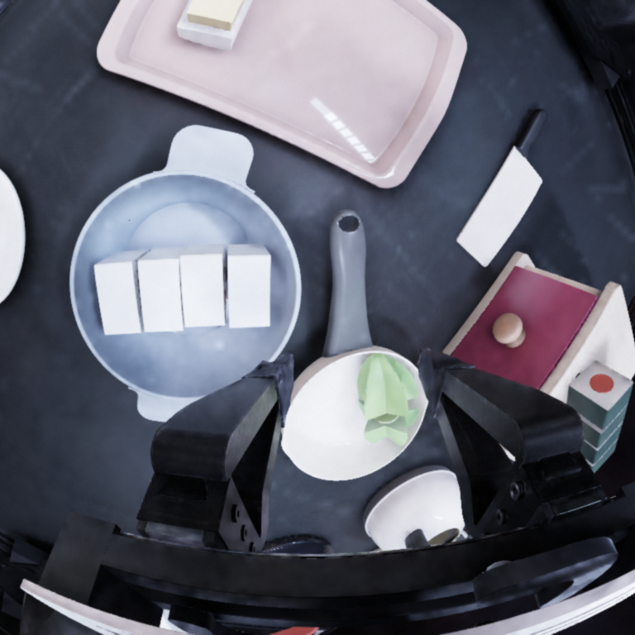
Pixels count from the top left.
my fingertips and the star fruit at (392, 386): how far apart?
Distance is 10.3cm.

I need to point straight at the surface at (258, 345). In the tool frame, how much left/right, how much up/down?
Move 5.3cm to the left and 2.4cm down.

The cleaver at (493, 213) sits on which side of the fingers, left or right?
My answer: right.

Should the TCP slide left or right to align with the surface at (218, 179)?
Left, no doubt.

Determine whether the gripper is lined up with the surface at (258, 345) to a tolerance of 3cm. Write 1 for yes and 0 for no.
0

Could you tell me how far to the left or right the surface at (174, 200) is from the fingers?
Roughly 10.1cm to the left.

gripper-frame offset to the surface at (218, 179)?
Go 6.0cm to the left, 7.2cm up and 3.2cm forward.

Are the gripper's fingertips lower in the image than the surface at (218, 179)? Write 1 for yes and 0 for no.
1.

